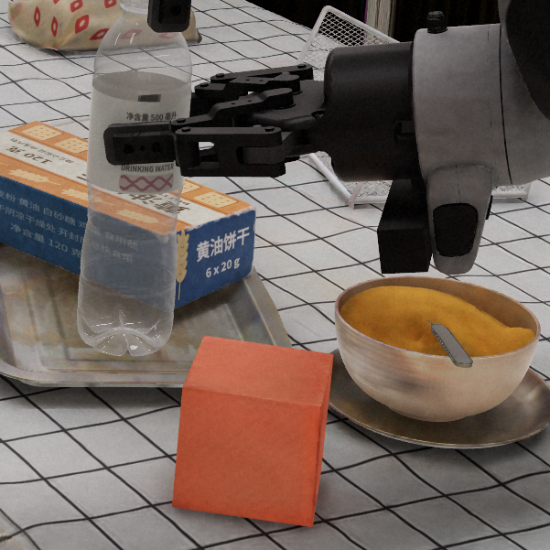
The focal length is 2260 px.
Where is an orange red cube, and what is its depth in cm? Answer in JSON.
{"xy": [230, 425], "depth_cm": 113.1}
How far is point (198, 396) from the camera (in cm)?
112.9
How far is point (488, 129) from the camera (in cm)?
118.3
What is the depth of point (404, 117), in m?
1.200
